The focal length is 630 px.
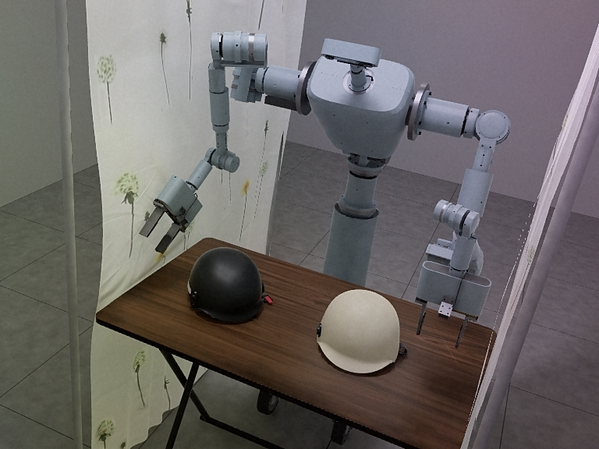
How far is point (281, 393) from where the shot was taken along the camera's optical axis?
1.516 metres

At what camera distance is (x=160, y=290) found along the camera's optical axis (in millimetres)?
1838

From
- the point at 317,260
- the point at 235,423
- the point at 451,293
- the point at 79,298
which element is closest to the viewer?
the point at 451,293

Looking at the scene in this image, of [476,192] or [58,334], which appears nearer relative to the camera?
[476,192]

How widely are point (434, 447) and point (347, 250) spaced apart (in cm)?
91.3

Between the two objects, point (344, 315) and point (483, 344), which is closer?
point (344, 315)

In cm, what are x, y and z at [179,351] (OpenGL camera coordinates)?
(-30.8, -32.9, -160.1)

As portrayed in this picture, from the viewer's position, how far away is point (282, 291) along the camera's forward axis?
1924 millimetres

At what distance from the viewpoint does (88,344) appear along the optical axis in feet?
8.875

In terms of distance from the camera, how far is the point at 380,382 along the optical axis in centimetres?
160.2

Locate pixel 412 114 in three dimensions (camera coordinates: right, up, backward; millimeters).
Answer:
(313, 307, -1759)

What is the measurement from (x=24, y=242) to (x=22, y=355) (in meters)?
1.000

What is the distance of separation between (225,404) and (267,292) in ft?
2.645

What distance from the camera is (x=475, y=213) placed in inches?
55.63

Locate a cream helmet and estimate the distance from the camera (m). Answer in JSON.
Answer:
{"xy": [366, 324], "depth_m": 1.600}

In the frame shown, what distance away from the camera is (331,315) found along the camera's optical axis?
1649mm

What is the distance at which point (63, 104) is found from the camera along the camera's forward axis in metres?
1.395

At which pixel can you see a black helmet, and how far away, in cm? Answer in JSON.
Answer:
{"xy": [223, 281], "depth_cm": 171.6}

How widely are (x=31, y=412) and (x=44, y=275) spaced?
980mm
